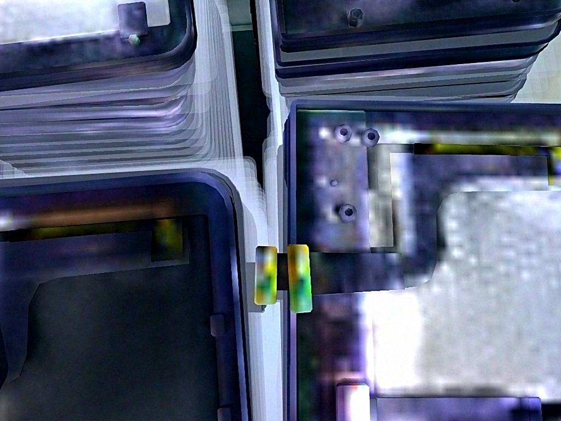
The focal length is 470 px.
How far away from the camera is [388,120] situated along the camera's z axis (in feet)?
0.423

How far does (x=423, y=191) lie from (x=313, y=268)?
0.139 ft

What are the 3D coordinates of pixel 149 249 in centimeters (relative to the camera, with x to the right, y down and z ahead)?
(-3.4, 1.0, 12.1)

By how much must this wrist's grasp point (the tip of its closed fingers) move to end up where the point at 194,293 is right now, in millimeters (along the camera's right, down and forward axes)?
(-24, 0, 39)

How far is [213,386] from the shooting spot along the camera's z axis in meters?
0.115

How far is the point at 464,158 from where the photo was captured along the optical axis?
4.99 inches

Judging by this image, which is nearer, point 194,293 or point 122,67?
point 194,293

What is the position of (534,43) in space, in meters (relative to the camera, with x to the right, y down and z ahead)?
(0.078, -0.051, 0.146)

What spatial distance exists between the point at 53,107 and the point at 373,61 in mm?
110

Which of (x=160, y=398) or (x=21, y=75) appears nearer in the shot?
(x=160, y=398)

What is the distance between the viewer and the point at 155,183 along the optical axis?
4.91 inches

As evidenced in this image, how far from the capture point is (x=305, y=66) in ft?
0.482

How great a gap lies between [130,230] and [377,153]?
0.068 m

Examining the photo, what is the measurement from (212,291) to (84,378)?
37mm

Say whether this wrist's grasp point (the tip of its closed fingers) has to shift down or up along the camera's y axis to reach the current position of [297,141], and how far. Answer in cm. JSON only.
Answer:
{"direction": "up", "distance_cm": 4.0}

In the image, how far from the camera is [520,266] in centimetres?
12.2

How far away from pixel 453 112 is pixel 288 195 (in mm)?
51

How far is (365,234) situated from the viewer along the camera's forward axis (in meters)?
0.122

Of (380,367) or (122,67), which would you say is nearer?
(380,367)

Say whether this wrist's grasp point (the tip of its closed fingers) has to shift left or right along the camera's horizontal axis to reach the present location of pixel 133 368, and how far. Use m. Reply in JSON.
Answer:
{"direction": "left", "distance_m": 0.039}

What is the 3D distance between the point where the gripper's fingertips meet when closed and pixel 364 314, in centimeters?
4.2

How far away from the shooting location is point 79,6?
5.67 inches

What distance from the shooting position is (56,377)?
0.378 ft

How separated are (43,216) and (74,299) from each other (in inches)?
0.92

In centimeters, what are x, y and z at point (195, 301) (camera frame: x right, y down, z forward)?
(-2.1, 2.3, 11.9)
